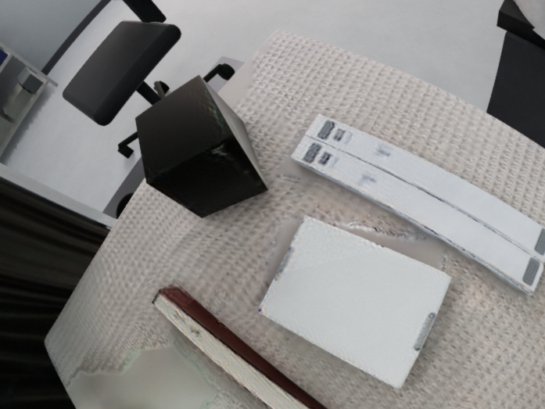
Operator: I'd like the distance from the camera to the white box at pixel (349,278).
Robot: About 25.4 cm from the camera.
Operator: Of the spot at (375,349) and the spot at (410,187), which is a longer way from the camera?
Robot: The spot at (410,187) sits farther back.
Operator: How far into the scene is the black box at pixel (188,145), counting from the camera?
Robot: It's roughly 27.5 cm from the lens.
